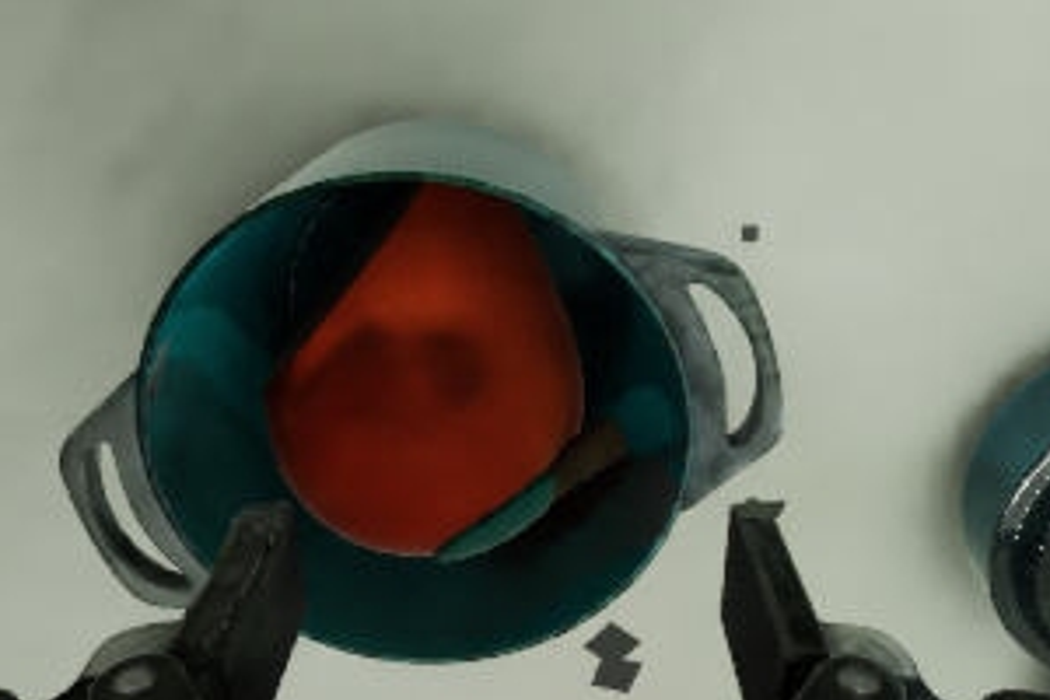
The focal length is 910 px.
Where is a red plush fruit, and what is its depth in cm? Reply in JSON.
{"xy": [425, 383], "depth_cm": 19.4}
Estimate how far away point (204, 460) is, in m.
0.211
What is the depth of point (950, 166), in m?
0.249
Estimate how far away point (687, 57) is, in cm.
23.4
